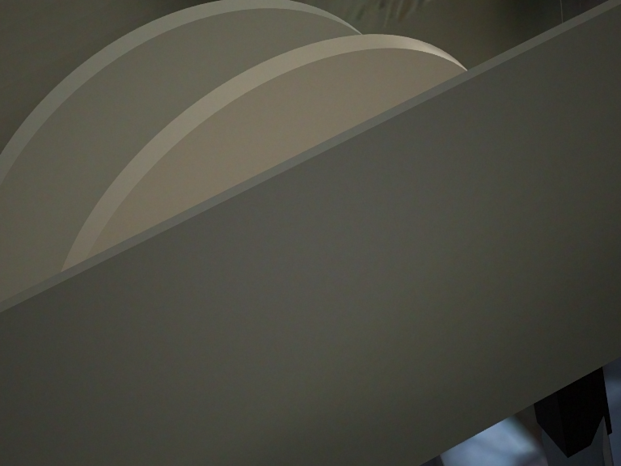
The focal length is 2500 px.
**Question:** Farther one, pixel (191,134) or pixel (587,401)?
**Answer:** Pixel (587,401)

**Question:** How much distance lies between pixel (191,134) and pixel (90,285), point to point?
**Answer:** ~2.7 inches

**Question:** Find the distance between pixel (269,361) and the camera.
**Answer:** ~36.3 inches

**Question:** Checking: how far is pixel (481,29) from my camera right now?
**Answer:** ~39.4 inches

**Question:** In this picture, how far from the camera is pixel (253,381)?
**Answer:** ~36.4 inches

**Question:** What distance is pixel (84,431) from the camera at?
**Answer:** ~35.1 inches

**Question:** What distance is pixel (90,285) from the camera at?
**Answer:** ~33.1 inches

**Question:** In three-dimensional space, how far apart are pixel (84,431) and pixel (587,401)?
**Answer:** ~14.1 inches

